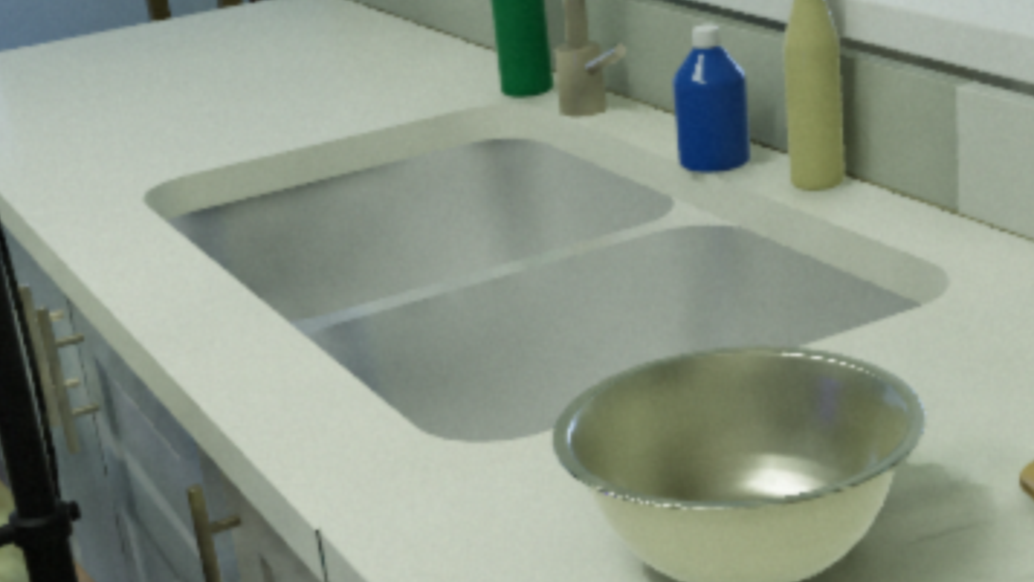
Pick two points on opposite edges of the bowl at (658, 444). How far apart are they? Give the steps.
Physical span ≈ 16.9 cm
Edges: (564, 467), (894, 467)
Span in the image = 894 − 564 = 330 px
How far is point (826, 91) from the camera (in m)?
1.48
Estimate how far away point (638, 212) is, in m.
1.73
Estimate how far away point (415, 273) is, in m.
1.91
